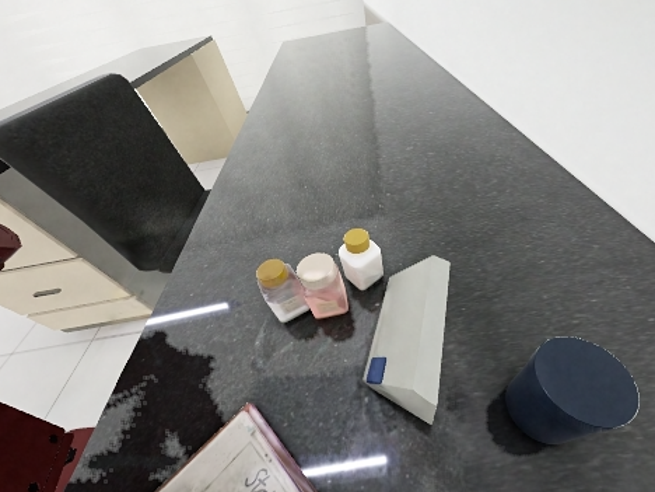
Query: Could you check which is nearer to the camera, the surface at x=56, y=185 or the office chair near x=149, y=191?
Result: the surface at x=56, y=185
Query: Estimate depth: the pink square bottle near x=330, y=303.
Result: about 27.5 cm
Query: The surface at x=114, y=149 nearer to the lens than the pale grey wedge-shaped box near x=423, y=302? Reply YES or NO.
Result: NO
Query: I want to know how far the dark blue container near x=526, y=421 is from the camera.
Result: about 15.6 cm
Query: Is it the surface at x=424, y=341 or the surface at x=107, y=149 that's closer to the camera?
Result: the surface at x=424, y=341
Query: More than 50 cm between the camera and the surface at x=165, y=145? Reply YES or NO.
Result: YES
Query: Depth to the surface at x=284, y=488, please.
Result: about 18.3 cm
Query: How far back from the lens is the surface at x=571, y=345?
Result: about 14.0 cm
